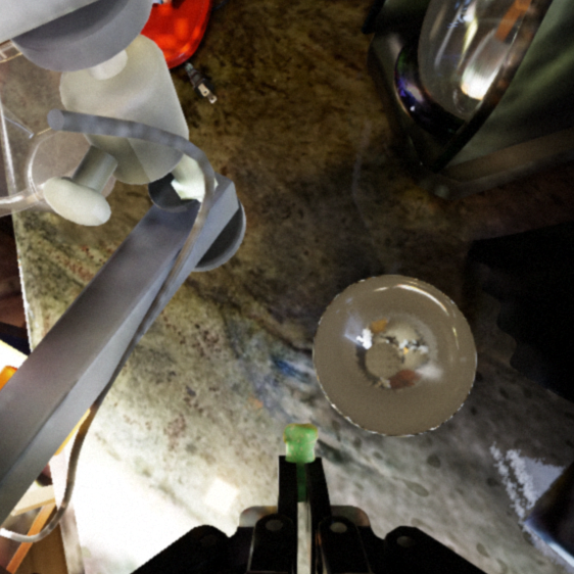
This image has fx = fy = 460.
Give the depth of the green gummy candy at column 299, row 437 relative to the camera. 175 millimeters
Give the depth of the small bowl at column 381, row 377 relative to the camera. 403 millimeters
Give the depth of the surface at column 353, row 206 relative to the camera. 445 millimeters
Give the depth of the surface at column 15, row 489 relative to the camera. 140 millimeters
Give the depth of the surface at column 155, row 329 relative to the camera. 429 millimeters
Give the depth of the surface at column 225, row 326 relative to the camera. 425 millimeters
